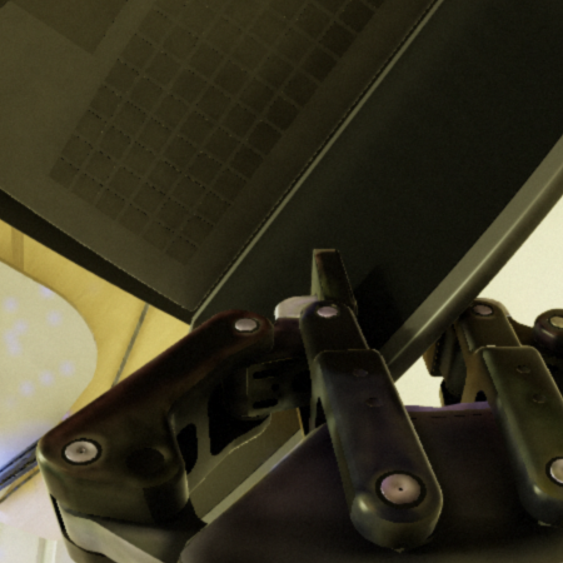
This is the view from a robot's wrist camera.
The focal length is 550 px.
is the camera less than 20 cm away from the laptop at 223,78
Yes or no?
no
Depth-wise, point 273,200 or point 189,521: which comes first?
point 189,521
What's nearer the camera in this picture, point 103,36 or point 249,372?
point 249,372
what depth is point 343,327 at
approximately 12 cm
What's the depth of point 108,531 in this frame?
approximately 8 cm
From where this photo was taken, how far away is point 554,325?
approximately 12 cm
